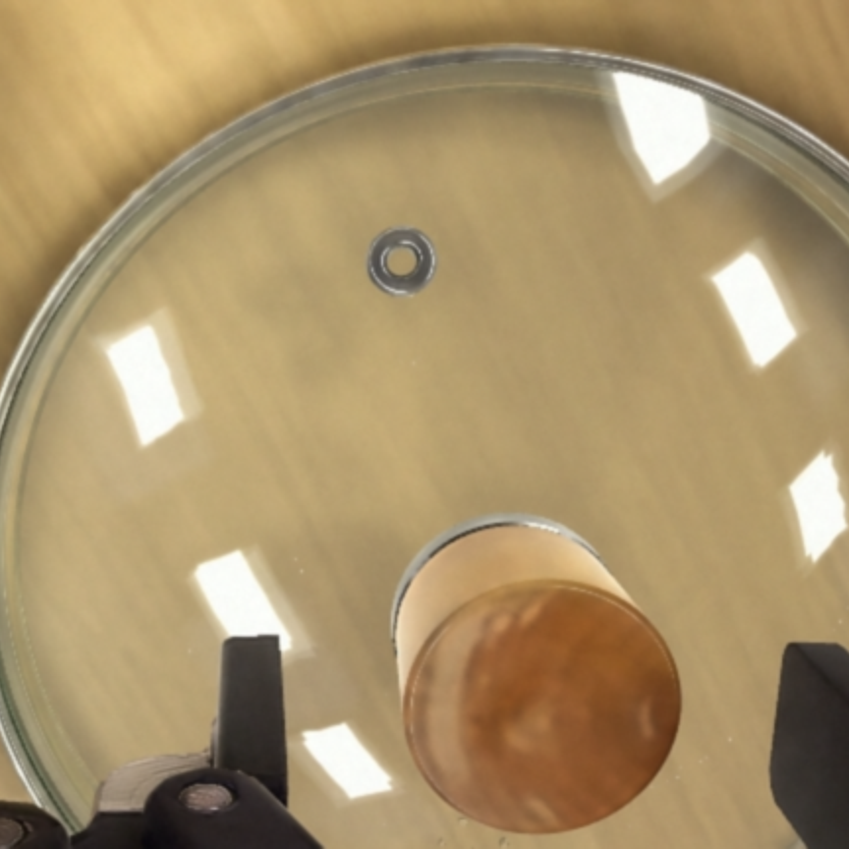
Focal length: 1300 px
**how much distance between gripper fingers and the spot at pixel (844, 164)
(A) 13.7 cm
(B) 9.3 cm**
(B)

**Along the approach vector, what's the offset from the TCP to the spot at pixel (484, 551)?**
1.3 cm

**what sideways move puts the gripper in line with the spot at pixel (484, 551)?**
0.3 cm to the left

